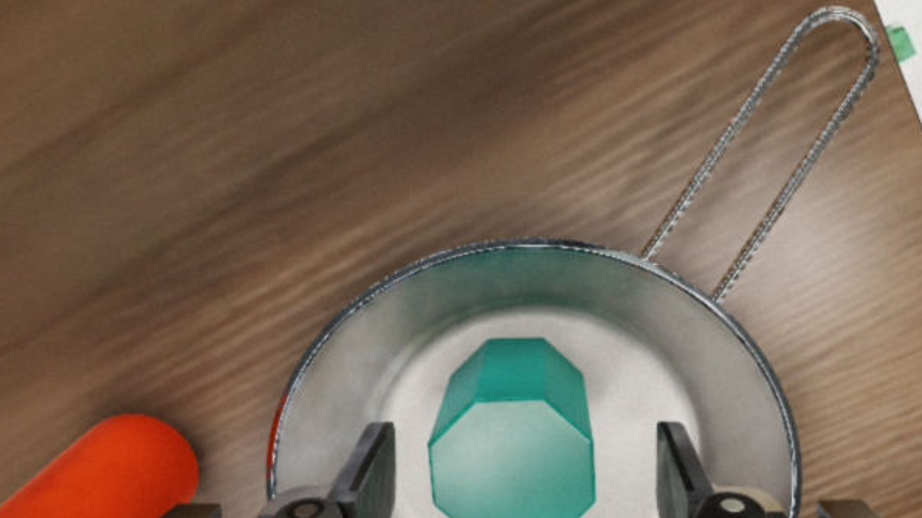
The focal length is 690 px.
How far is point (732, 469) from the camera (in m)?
0.190
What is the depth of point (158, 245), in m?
0.186
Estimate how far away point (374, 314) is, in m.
0.169
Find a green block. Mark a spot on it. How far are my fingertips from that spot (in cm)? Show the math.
Where the fingertips would meet: pixel (525, 451), depth ~ 17.6 cm
Green block: pixel (532, 430), depth ~ 15.3 cm
Ahead = object depth - fingertip depth = 15.3 - 17.6 = -2.3 cm
Right of the fingertips ~ 0.2 cm
Down from the fingertips ~ -1.1 cm
Total distance = sqrt(ahead**2 + right**2 + down**2) = sqrt((-2.3)**2 + 0.2**2 + (-1.1)**2) = 2.6 cm
